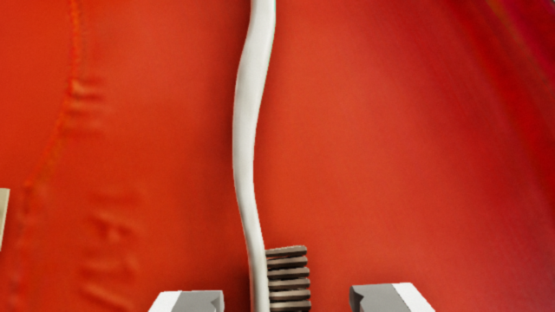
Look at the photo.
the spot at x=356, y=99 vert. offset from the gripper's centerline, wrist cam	up: 2.2 inches
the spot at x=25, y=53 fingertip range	4.4 inches
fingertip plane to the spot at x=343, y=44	1.4 inches
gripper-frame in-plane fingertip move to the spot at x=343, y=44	right: 0.8 inches / up: 2.9 inches
